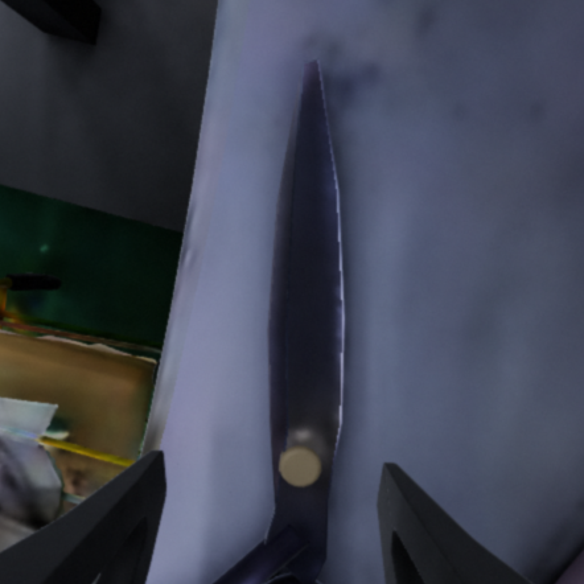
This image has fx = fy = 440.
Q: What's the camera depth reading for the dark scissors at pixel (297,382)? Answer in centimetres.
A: about 12.4 centimeters
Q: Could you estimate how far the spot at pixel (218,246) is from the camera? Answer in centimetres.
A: about 12.9 centimeters
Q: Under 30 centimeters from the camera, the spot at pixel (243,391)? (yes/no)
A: yes
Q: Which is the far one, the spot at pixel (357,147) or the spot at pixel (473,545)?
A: the spot at pixel (357,147)
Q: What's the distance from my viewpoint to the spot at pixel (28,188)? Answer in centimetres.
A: about 67.6 centimeters
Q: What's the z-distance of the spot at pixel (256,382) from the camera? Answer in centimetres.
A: about 13.4 centimeters
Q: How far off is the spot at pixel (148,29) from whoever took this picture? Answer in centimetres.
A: about 63.9 centimeters
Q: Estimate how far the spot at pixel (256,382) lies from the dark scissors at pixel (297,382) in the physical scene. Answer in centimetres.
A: about 1.6 centimeters
